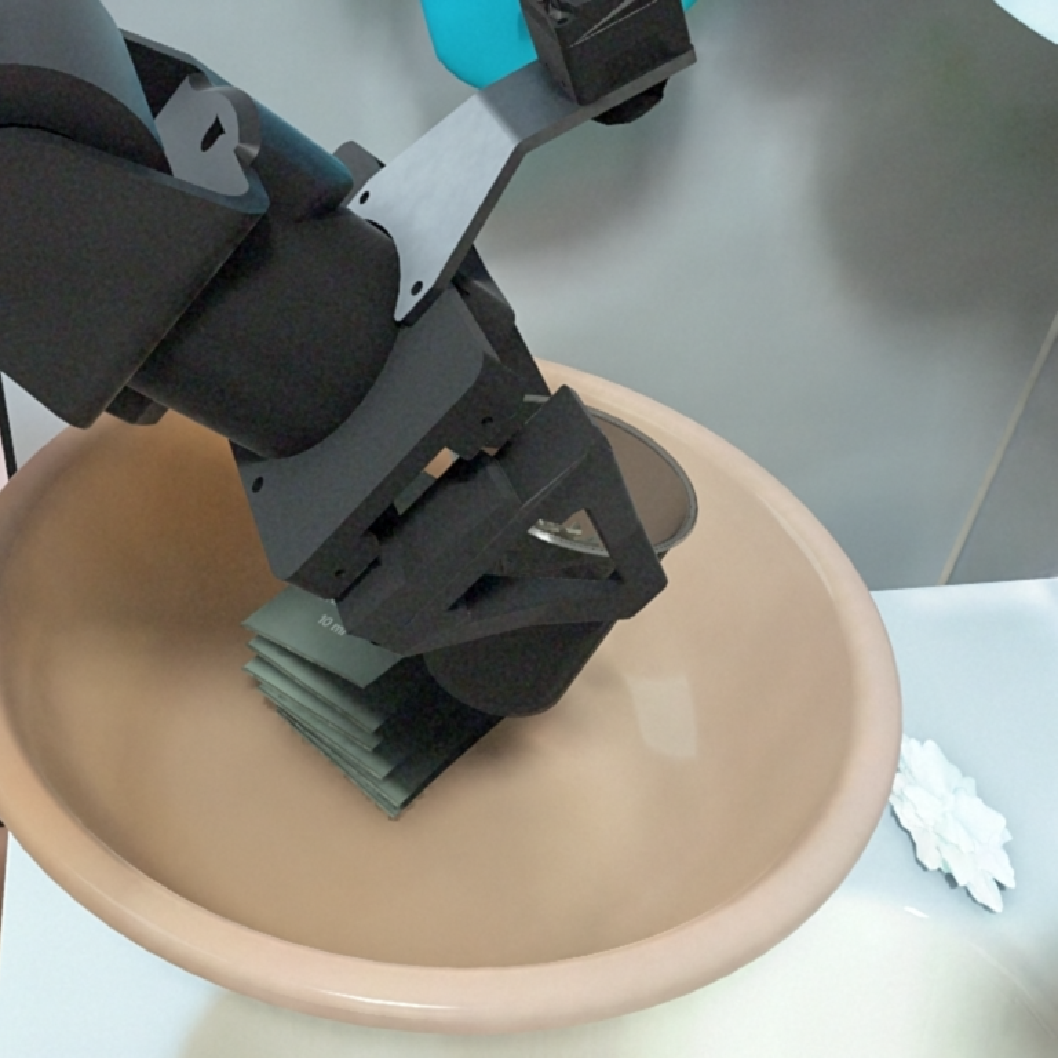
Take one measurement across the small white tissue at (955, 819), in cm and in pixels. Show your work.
Actual size ≈ 3.0 cm
Endpoints: (917, 849), (980, 800)
Apparent size = sqrt((980 - 917)^2 + (849 - 800)^2) = 80 px
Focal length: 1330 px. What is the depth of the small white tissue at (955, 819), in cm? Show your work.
Distance = focal length * actual size / apparent size = 1330 * 3.0 / 80 = 49.9 cm
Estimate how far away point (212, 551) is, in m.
0.544
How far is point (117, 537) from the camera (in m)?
0.508
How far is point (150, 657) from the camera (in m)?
0.517
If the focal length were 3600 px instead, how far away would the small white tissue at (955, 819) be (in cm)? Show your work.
Distance = focal length * actual size / apparent size = 3600 * 3.0 / 80 = 135.0 cm
